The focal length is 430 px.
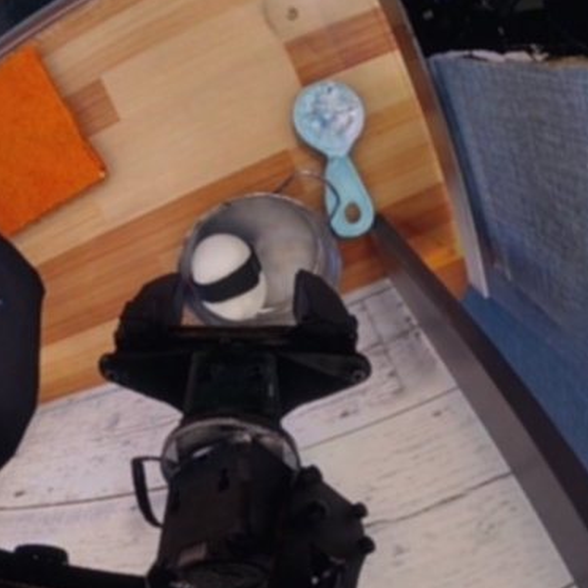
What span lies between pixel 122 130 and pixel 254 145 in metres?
0.080

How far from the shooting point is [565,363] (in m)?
0.279

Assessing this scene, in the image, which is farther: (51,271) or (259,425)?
(51,271)

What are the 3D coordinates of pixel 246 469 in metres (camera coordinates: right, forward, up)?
(-0.010, 0.095, -0.041)

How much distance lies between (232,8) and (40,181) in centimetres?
15.8

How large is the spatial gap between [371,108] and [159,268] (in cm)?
16.8

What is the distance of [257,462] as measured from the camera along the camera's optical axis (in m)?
0.100

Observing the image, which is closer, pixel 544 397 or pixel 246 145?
pixel 246 145

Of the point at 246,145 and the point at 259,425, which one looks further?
the point at 246,145

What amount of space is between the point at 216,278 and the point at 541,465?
187 millimetres

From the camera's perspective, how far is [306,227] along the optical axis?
0.880 feet

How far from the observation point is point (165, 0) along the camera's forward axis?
7.78 inches

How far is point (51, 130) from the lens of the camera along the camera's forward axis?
0.216 metres

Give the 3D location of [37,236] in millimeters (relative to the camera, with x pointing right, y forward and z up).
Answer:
(-171, 253, 34)

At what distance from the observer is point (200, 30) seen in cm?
20.9

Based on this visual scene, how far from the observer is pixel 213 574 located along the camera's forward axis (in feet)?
0.268

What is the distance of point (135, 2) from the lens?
195mm
